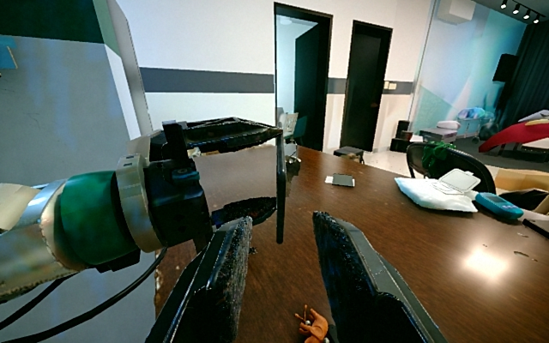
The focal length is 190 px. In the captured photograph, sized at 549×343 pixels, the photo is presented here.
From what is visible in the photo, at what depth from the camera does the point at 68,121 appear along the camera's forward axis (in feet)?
1.346

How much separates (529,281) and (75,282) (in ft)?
3.121

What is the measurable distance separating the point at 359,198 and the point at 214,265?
1.650 feet

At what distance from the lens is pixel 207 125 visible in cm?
12.4

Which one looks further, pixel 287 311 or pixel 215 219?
pixel 287 311

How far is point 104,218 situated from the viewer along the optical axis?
10.2cm

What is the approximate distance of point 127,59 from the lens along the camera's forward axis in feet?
2.506

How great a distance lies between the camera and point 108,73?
414mm

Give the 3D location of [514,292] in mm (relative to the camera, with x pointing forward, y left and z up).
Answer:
(248, -319, -161)

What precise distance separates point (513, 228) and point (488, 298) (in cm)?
24.5

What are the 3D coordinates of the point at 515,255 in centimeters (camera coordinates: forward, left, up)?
(30.6, -39.7, -13.9)

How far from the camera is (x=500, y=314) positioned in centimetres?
22.3

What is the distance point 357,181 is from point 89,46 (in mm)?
748

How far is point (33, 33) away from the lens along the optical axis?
354 mm

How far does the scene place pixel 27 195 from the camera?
108 millimetres

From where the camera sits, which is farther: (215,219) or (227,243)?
(215,219)

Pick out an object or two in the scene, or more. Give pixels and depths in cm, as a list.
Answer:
- blue timer [496,205]: 40.3 cm
- white package [428,190]: 47.0 cm
- dark rectangular slab [348,183]: 58.1 cm
- black framed card holder [284,183]: 11.1 cm
- keychain [318,335]: 19.1 cm

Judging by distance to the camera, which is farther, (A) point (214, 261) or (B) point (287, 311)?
(B) point (287, 311)
